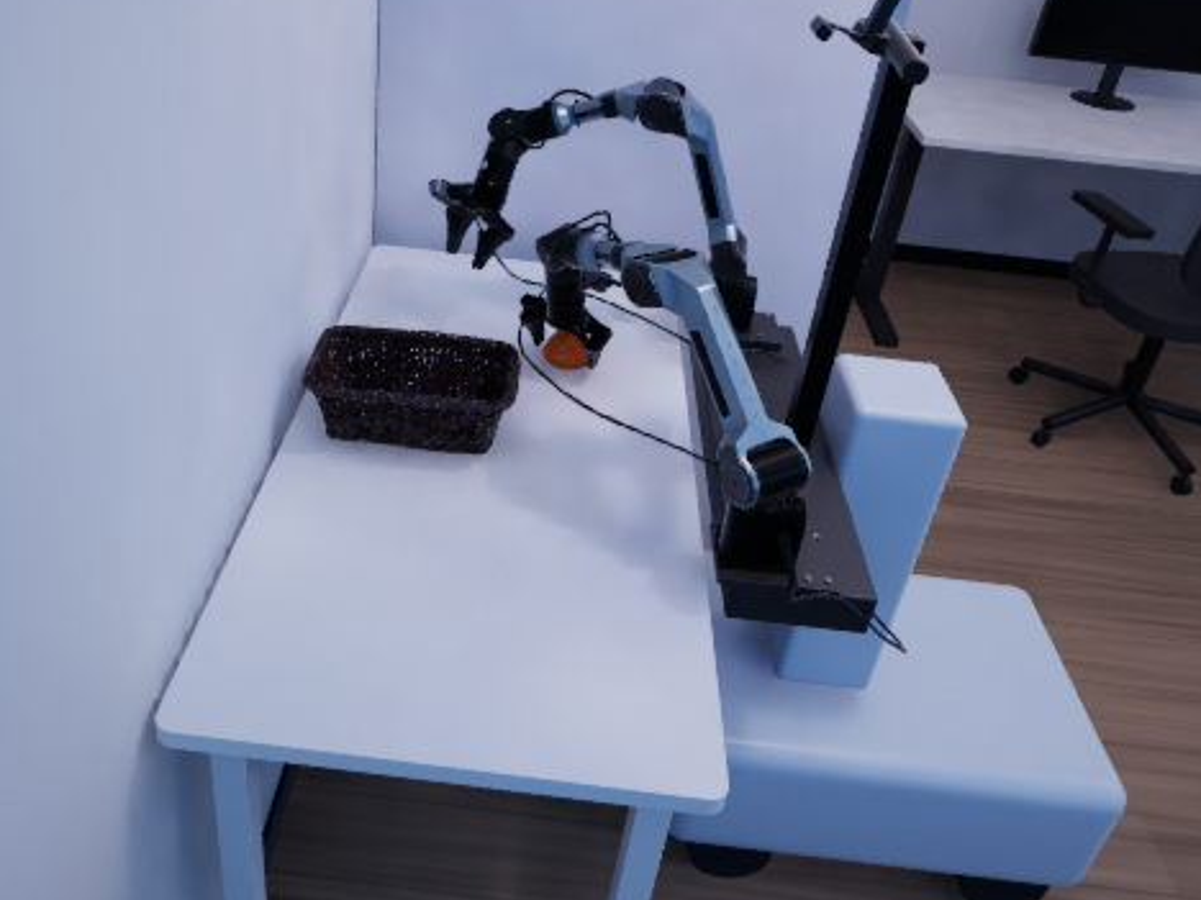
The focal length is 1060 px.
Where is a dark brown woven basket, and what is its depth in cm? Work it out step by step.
Position in the image: (378, 403)
Opposite edges: (303, 375), (515, 401)
Size in pixels = sqrt((515 - 303)**2 + (401 - 375)**2) = 214 px
Physical size ~ 29.7 cm
Distance = focal length * physical size / size in pixels = 1060 * 29.7 / 214 = 147.1 cm
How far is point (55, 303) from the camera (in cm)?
78.6
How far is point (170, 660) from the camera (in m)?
1.155
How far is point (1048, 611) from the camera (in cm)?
245.0
